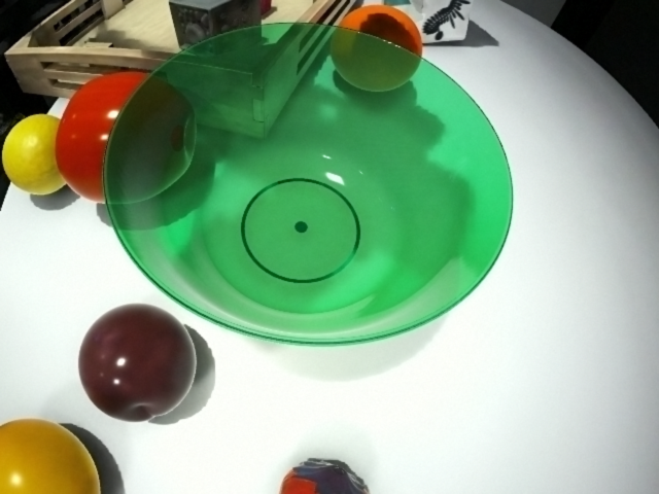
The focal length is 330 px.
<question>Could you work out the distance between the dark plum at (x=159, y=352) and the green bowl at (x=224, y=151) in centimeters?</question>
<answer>11 cm.</answer>
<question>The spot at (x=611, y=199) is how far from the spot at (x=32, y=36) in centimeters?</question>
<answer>60 cm.</answer>
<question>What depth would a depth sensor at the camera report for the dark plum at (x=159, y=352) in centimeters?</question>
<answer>10 cm.</answer>
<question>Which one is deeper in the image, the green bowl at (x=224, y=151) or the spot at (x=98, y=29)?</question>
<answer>The spot at (x=98, y=29).</answer>
